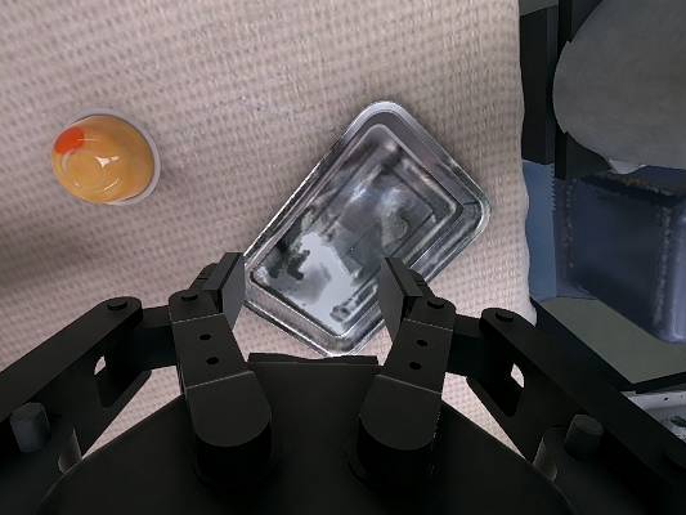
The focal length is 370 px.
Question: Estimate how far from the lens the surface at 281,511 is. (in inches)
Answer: I'd estimate 2.1 inches.

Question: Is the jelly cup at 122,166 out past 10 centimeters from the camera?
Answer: Yep

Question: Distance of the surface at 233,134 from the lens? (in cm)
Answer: Roughly 33.5 centimeters.

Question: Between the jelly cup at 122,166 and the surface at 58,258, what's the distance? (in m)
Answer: Approximately 0.149 meters.

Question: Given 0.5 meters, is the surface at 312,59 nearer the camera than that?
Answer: Yep

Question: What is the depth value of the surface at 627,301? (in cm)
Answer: It's roughly 52.1 centimeters from the lens.

